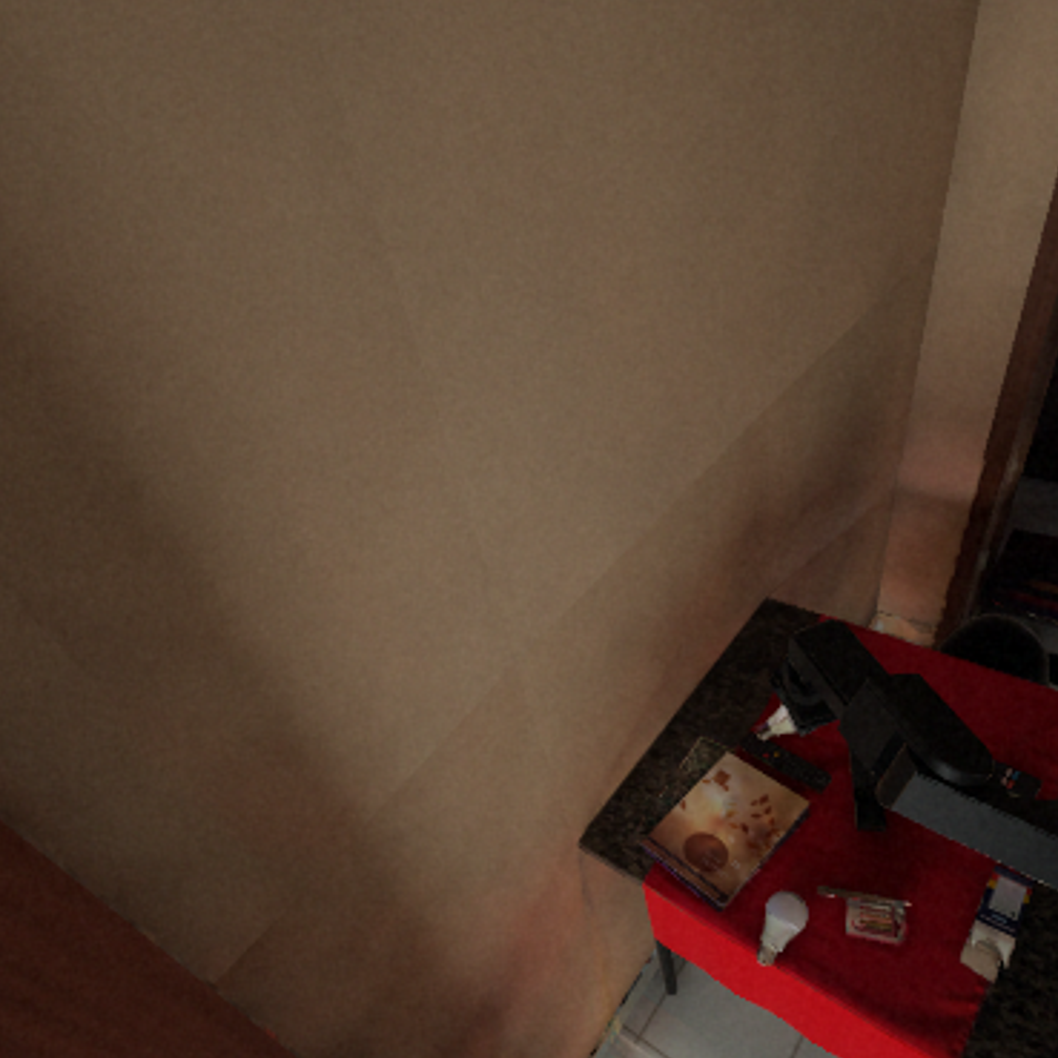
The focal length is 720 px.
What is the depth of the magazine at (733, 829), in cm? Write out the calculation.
Physical span ~ 16.3 cm
Opposite edges: (688, 792), (765, 856)
Apparent span = sqrt((765 - 688)**2 + (856 - 792)**2) = 100 px
Depth = focal length * physical span / apparent span = 720 * 16.3 / 100 = 117.4 cm
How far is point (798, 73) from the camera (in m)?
0.964
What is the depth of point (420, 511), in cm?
69.1
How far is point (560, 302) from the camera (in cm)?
75.1
